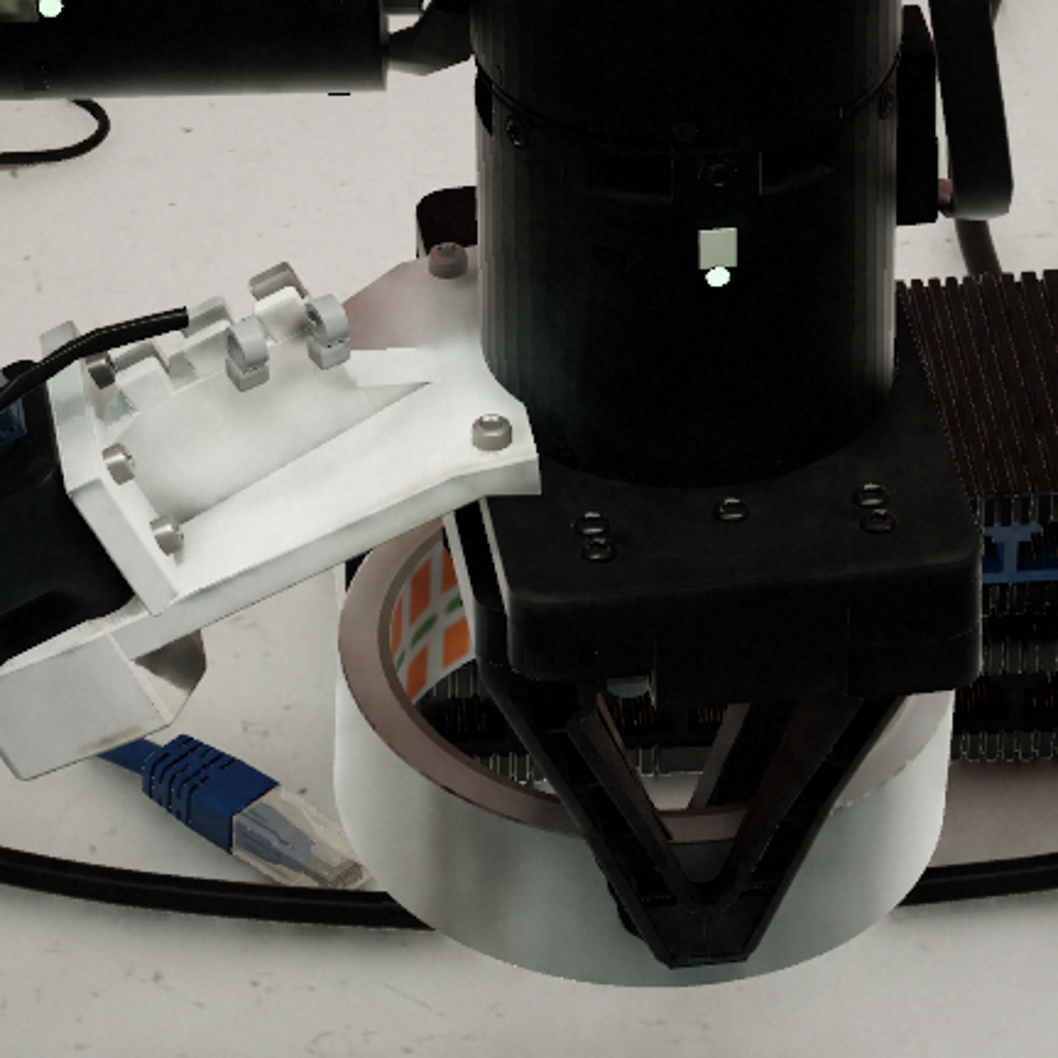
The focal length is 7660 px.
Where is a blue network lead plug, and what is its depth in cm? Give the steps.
Pixel: (228, 789)
Endpoints: (149, 755), (362, 883)
Apparent span = √((362 − 149)² + (883 − 755)²) = 249 px
Actual span ≈ 4.4 cm
Distance = focal length × actual span / apparent span = 7660 × 4.4 / 249 = 135.4 cm
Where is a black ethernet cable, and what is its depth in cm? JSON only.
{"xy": [373, 904], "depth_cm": 127.1}
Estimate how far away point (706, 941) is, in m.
1.107
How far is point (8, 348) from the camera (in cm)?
141.0
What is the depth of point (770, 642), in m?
1.023
